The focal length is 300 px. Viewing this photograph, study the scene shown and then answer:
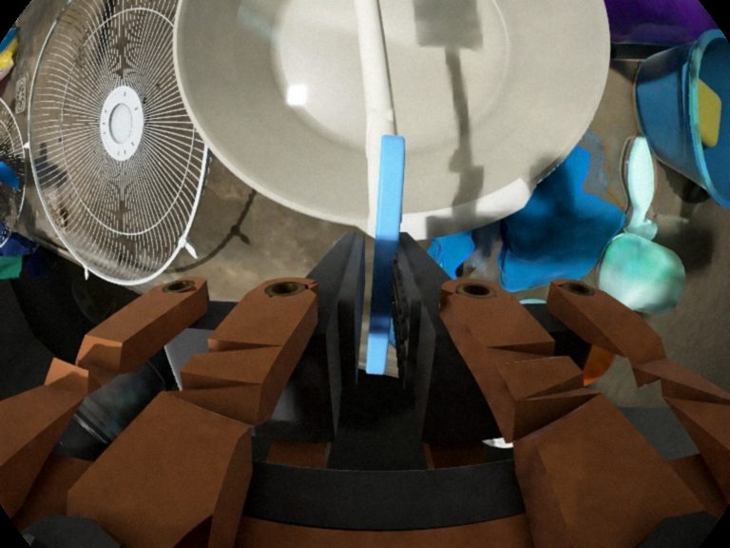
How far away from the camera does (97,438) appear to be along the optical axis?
29.0 cm

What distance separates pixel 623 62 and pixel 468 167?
25.3 cm

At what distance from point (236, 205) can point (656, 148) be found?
1.613 feet

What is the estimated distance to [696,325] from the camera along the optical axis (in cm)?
30.5

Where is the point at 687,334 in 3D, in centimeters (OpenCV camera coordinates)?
(61.7, 11.5, 31.6)

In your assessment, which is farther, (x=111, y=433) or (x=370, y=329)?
(x=111, y=433)

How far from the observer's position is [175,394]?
0.063ft

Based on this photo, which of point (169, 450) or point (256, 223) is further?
point (256, 223)

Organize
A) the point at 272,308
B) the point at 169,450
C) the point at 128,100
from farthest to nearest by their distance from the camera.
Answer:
1. the point at 128,100
2. the point at 272,308
3. the point at 169,450

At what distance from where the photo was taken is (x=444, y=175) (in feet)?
0.694

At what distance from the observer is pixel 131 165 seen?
11.67 inches

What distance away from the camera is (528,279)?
0.270 metres

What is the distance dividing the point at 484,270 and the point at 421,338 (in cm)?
30.0

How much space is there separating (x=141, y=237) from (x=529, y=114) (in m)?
0.509

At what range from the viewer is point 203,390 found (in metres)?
0.020

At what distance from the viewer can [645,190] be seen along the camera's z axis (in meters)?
0.216

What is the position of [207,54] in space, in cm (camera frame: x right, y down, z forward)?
(-12.3, -17.1, 16.5)
